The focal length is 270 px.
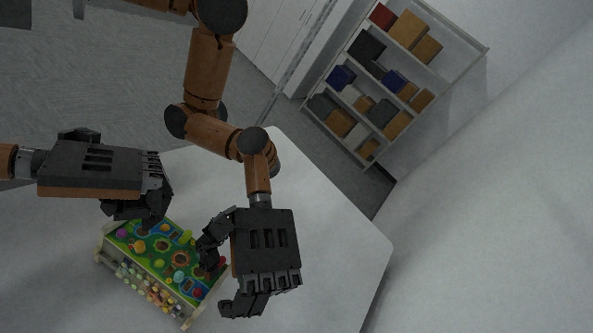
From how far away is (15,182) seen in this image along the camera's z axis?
3.117 feet

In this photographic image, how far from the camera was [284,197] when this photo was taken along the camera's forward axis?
1041 millimetres

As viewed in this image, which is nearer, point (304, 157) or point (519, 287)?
point (519, 287)

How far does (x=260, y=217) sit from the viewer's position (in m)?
0.51

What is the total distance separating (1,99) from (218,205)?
1707mm

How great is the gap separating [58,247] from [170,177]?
0.32 meters

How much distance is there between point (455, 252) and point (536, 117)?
94.5cm

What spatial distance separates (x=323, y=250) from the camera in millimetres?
960

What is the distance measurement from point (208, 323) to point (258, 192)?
1.095 ft

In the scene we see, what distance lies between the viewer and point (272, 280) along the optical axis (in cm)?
46.1

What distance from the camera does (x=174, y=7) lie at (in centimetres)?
62.1

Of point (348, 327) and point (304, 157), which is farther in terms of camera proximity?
point (304, 157)

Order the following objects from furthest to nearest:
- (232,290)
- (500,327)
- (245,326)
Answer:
(232,290) > (245,326) > (500,327)

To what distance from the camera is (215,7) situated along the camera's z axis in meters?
0.62

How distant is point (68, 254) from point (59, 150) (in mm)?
278

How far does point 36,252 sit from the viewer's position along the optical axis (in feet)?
1.73

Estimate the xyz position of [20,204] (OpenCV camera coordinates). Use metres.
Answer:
(-0.582, 0.081, 0.567)

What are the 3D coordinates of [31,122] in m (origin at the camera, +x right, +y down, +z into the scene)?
(-1.540, -0.255, 1.556)

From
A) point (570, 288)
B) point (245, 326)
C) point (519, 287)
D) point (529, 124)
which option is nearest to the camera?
point (570, 288)

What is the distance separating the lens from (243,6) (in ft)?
2.11

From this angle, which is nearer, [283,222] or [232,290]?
[283,222]

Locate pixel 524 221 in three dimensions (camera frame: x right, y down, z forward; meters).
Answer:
(0.599, 0.145, 0.703)

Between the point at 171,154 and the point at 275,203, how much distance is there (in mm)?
392
